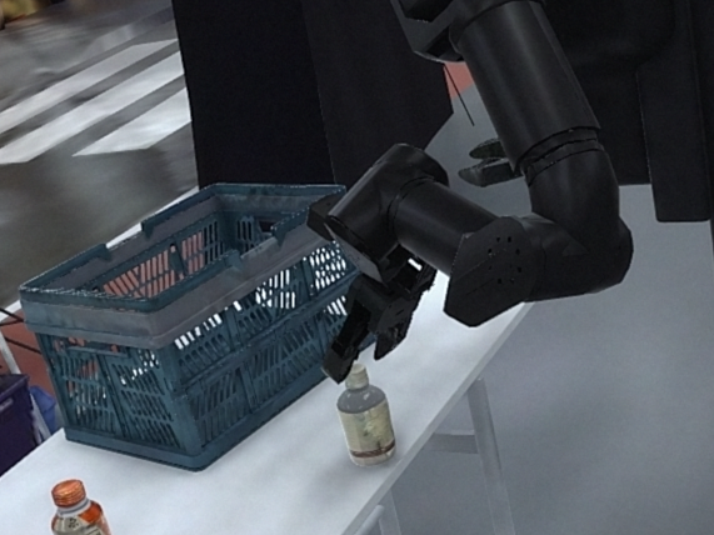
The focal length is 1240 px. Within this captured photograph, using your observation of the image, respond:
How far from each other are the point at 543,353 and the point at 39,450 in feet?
6.251

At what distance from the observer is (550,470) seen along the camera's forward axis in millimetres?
2908

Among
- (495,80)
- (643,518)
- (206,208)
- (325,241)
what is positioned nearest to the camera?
(495,80)

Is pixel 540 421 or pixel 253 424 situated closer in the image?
pixel 253 424

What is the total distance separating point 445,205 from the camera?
1216 millimetres

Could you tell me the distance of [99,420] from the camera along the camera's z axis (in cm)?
179.6

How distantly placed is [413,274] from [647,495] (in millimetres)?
1489

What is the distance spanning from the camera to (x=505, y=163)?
5.637 ft

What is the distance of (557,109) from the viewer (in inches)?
42.68

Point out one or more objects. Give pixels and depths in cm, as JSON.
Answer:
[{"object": "bottle", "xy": [359, 416], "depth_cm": 155.9}, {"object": "dark teal basket", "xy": [256, 379], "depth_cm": 176.4}]

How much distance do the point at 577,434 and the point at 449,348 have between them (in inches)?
49.30

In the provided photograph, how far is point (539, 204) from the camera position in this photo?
42.75 inches

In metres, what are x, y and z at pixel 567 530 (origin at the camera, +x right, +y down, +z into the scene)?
(0.452, 0.566, 2.676)

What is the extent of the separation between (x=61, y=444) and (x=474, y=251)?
0.966 meters

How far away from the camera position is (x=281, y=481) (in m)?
1.606

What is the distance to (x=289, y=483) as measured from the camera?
159.9 centimetres

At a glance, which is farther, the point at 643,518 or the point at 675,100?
the point at 643,518

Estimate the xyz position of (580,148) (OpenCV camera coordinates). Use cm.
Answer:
(19.3, -10.3, 107.6)
